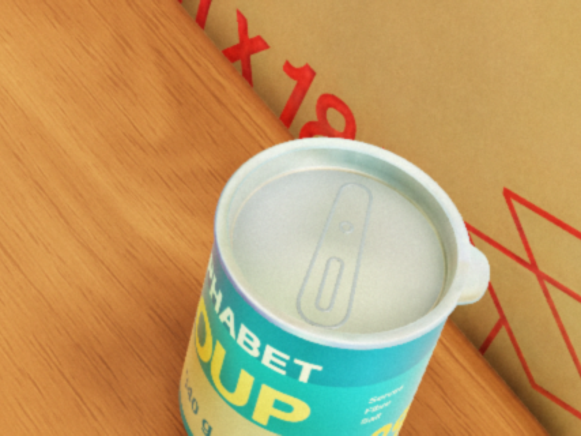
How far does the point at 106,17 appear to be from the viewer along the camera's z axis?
0.547 metres

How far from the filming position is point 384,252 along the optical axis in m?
0.410

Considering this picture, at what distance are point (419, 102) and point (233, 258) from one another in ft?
0.389

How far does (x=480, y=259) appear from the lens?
40.4cm

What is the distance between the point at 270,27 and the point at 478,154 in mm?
97

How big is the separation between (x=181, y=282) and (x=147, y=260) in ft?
0.042

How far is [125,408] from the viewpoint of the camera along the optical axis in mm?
452

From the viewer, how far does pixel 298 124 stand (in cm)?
53.5

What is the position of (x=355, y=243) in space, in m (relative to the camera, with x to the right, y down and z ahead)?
(0.017, 0.006, 0.410)

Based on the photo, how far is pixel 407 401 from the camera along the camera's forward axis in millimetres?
426

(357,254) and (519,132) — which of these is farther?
(519,132)

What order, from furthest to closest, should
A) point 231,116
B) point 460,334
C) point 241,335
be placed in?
point 231,116
point 460,334
point 241,335

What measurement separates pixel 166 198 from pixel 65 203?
32 mm

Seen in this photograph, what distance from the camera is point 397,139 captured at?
49.9cm

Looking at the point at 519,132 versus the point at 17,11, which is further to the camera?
the point at 17,11

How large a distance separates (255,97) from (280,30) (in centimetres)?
2.4

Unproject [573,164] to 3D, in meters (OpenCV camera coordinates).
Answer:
(0.079, -0.015, 0.445)

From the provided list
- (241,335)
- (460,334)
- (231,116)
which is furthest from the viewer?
(231,116)

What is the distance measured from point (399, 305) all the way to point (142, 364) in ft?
0.313

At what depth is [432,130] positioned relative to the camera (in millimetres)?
486

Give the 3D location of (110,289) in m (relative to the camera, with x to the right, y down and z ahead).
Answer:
(-0.053, 0.021, 0.476)

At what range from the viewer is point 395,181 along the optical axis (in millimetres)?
423

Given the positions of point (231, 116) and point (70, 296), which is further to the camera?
point (231, 116)
